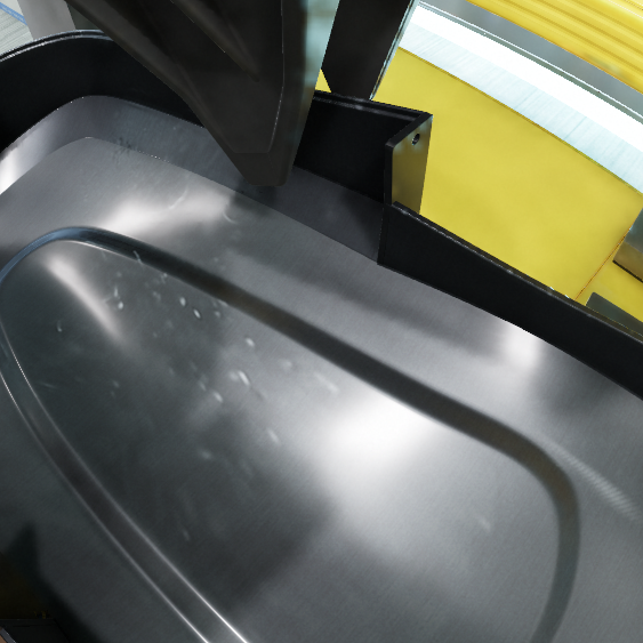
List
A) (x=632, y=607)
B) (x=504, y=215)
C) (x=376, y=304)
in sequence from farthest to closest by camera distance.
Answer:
(x=504, y=215), (x=376, y=304), (x=632, y=607)

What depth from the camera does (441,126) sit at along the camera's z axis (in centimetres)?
99.7

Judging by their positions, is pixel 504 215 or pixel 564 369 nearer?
pixel 564 369

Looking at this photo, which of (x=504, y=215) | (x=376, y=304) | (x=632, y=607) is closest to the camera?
(x=632, y=607)

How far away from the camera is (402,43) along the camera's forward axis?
1507mm

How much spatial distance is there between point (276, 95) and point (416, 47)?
5.253ft

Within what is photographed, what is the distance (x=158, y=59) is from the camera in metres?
0.105

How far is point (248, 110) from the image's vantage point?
0.110m

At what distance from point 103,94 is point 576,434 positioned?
0.619 feet

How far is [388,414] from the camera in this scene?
130 mm

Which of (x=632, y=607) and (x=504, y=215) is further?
(x=504, y=215)

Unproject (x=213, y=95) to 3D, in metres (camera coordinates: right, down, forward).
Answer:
(-0.022, -0.047, 0.112)

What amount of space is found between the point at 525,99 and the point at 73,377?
1.490 m

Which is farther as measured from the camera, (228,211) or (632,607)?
(228,211)

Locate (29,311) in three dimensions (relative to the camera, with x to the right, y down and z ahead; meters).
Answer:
(-0.086, -0.001, 0.154)

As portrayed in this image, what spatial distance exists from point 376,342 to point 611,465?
64 mm

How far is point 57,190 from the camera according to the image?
182mm

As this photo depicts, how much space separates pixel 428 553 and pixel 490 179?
2.951ft

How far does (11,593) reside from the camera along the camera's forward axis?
0.341 ft

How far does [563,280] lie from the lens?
821mm

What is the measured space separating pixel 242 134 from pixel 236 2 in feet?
0.112

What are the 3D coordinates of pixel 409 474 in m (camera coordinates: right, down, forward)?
(0.020, 0.034, 0.124)

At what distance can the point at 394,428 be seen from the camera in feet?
0.423
